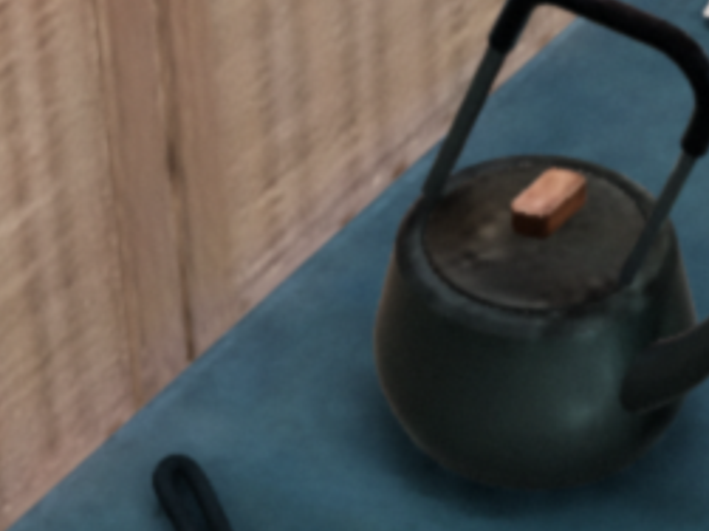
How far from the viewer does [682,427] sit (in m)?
0.950

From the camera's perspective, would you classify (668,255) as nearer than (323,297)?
Yes

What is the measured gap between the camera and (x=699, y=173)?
3.408 feet

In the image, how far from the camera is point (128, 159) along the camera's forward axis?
1480mm

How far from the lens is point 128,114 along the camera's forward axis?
1465mm

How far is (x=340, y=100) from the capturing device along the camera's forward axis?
159.5 cm

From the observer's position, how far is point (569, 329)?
35.13 inches

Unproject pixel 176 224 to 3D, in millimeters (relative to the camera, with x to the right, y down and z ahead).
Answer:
(-84, -19, 1528)

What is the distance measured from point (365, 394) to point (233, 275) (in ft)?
2.001

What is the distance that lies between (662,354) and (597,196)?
2.23 inches

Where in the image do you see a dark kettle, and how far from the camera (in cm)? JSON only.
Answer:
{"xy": [526, 410], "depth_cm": 90.3}

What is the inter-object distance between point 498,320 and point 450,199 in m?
0.053

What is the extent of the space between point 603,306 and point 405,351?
0.060 m

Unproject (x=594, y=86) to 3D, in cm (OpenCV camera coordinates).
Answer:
(8.0, -6.0, 107.5)

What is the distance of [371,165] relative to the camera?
1642 millimetres

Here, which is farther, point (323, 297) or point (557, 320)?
point (323, 297)

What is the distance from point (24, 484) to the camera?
1.537 meters
